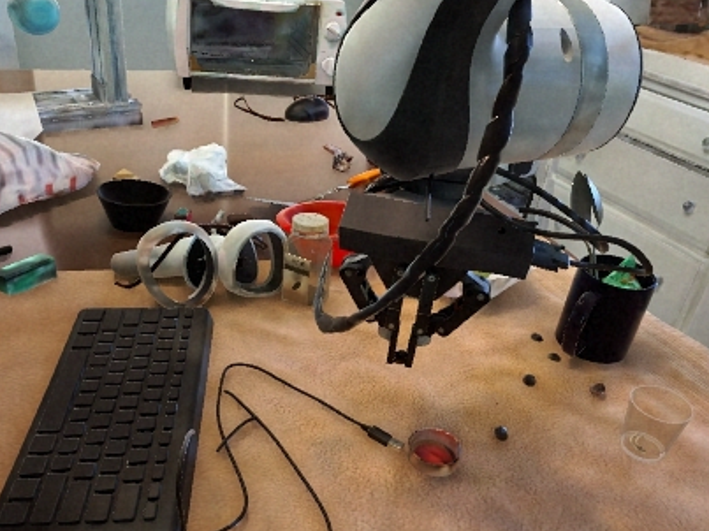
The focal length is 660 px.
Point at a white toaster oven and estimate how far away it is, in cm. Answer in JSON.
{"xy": [248, 16], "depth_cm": 139.5}
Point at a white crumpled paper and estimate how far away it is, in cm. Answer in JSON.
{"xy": [182, 173], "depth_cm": 102.4}
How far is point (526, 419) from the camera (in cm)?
63.7
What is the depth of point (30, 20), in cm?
105.4
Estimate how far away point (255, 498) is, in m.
0.519
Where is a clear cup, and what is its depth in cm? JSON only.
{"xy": [648, 442], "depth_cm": 58.0}
